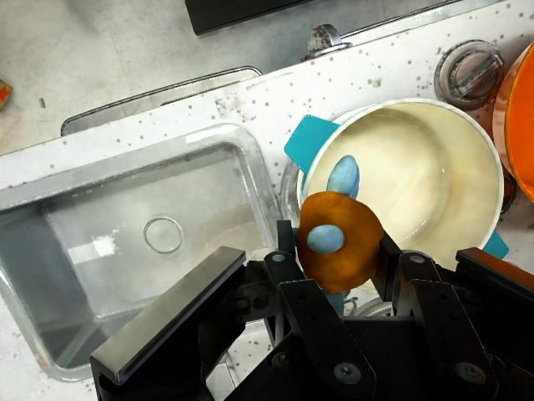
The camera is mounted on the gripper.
The side offset from the fingertips to the stove knob located at (x=481, y=80) works out to 12.6 centimetres right.
In the gripper's frame, the stove knob located at (x=481, y=80) sits relative to its pointing line, up or down, at 7.2 centimetres up.
From the lens, the stove knob located at (x=481, y=80) is about 24.8 centimetres away.
